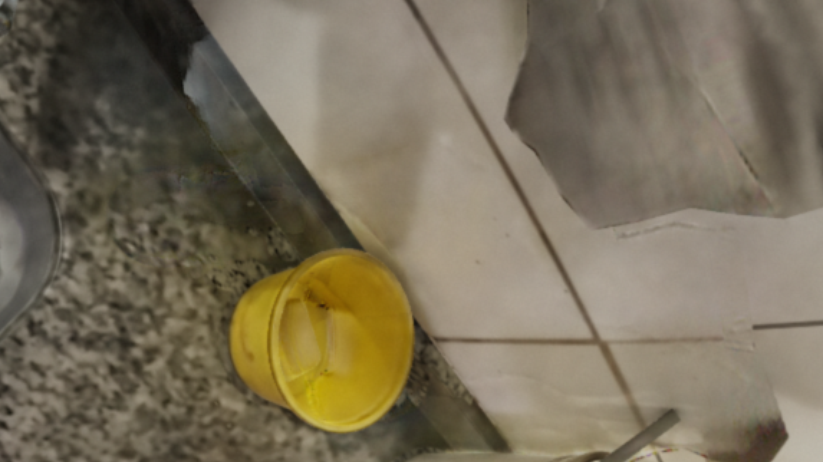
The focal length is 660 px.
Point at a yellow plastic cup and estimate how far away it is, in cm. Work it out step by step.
Location: (362, 386)
Edge pixels: (244, 385), (410, 308)
Span in the image = sqrt((410 - 244)**2 + (385 - 308)**2) = 183 px
Actual span ~ 12.8 cm
Distance from the camera = focal length * actual span / span in the image = 660 * 12.8 / 183 = 46.2 cm
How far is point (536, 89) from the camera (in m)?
0.222
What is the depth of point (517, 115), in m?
0.228
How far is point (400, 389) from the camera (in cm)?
44.6
